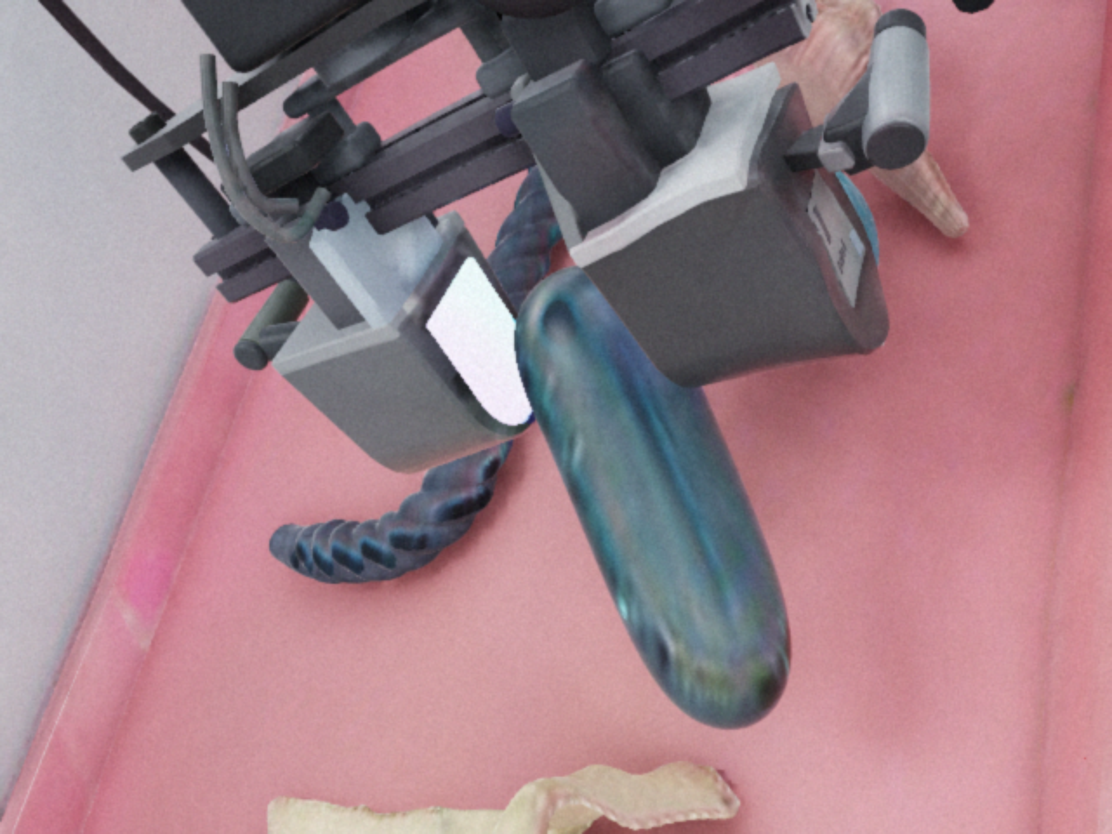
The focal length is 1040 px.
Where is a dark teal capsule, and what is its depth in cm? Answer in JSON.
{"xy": [671, 574], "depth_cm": 14.4}
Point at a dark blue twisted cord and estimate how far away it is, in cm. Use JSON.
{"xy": [344, 551], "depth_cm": 25.9}
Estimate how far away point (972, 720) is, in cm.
16.6
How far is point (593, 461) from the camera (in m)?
0.148
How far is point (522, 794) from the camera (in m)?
0.163
